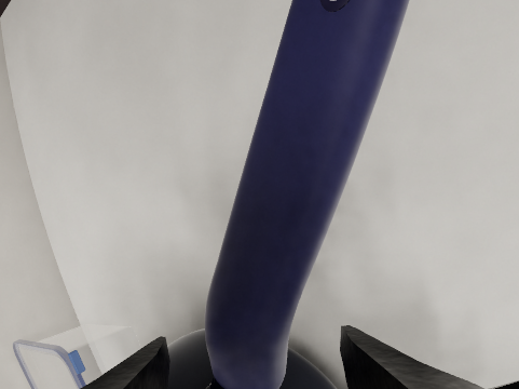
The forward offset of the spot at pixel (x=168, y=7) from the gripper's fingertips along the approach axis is 106 mm.
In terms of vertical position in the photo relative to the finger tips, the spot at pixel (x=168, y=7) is further up.
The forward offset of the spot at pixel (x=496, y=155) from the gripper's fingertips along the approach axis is 18 mm.
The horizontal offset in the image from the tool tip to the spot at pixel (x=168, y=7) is 47 mm to the left.
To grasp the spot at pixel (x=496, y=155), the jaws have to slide right.
